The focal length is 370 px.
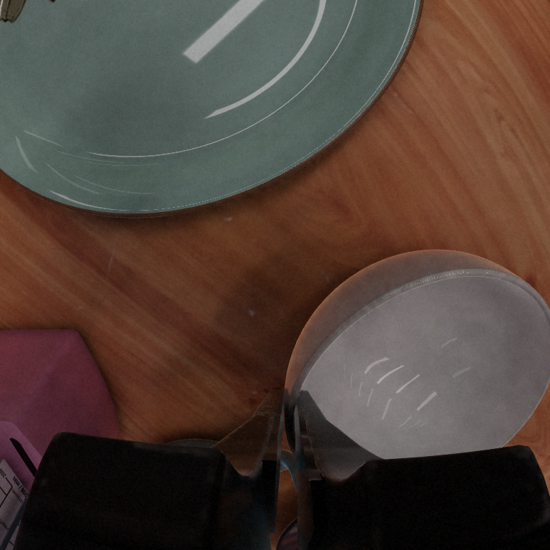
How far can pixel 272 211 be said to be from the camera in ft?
0.523

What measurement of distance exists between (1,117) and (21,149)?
2.0 centimetres

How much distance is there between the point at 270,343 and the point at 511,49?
19.5 cm

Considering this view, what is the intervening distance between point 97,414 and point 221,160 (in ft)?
0.485

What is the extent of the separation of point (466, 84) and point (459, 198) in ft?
0.182

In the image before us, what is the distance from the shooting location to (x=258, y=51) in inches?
4.93

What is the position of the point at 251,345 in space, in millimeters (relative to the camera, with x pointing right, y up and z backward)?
(-12, -36, -186)

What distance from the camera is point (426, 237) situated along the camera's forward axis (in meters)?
0.167

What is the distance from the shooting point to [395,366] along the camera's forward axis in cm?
18.5

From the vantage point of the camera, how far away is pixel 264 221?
0.161 m

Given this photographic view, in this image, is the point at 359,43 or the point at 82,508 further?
the point at 359,43

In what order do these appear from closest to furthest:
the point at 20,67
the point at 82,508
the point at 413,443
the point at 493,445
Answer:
the point at 82,508
the point at 20,67
the point at 493,445
the point at 413,443

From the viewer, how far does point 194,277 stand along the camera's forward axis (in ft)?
0.555

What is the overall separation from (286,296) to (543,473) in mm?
353

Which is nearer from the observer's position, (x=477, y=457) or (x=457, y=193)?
(x=477, y=457)

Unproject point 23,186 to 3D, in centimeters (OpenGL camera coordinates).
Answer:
(-10.1, 3.8, -12.2)

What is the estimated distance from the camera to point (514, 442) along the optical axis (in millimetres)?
241

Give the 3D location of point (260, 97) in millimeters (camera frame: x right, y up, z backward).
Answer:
(-6, 69, -132)

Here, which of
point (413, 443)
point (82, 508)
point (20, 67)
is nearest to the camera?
point (82, 508)

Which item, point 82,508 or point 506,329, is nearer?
point 82,508

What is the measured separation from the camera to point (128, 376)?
190mm

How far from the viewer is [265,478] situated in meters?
0.069
